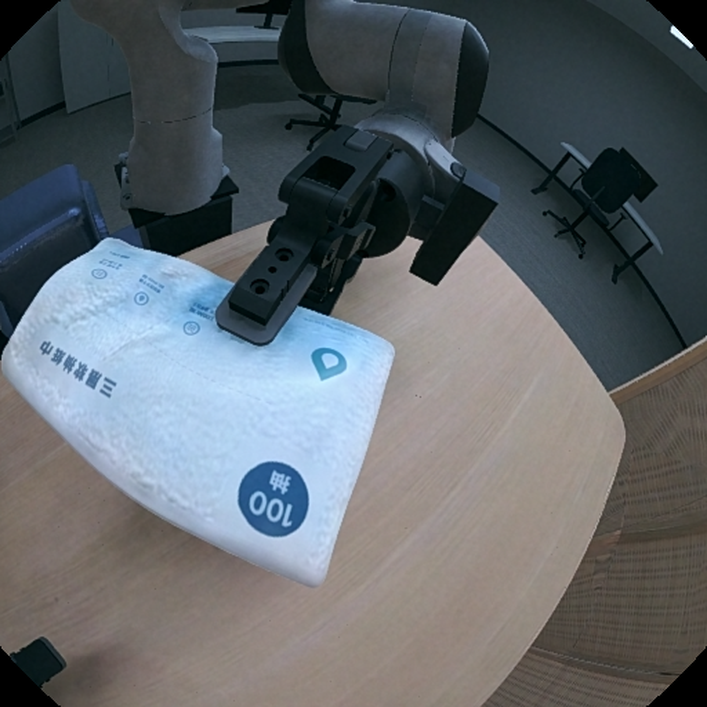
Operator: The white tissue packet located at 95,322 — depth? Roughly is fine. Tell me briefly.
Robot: Estimated at 9 centimeters.
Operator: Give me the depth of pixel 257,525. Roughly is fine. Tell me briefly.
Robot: Close to 8 centimeters.
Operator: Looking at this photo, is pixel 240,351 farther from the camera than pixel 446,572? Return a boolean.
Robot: False
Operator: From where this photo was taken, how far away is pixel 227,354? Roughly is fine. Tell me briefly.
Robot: About 9 centimeters from the camera.
